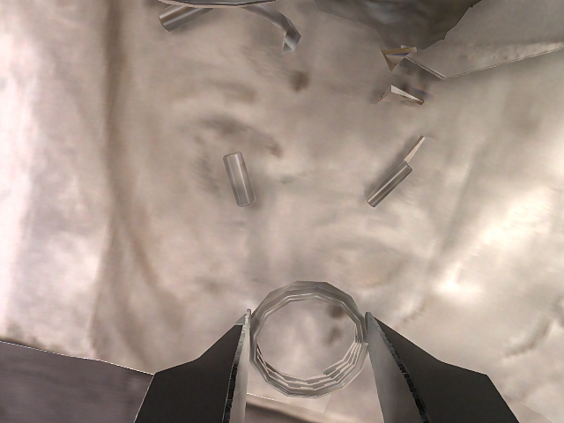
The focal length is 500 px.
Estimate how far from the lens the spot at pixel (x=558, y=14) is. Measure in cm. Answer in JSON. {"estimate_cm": 10.5}
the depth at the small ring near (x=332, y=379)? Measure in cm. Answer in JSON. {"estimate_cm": 10.7}
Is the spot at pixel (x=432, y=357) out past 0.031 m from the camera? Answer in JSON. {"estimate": true}
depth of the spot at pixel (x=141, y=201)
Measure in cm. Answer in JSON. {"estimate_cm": 11.1}
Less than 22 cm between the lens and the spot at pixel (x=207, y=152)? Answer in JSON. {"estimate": true}
